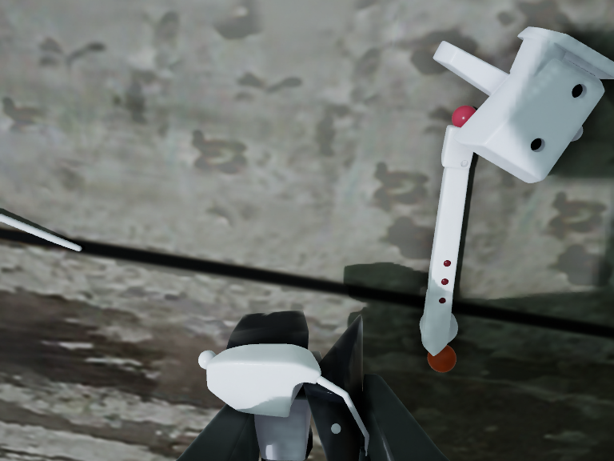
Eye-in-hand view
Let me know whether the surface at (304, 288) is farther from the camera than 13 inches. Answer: nope
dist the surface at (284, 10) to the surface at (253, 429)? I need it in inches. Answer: 3.4 inches
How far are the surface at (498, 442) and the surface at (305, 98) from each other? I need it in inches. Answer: 4.8 inches
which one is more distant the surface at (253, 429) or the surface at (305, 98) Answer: the surface at (305, 98)
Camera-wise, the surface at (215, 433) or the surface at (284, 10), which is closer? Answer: the surface at (215, 433)
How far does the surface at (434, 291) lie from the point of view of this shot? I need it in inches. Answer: 5.7 inches
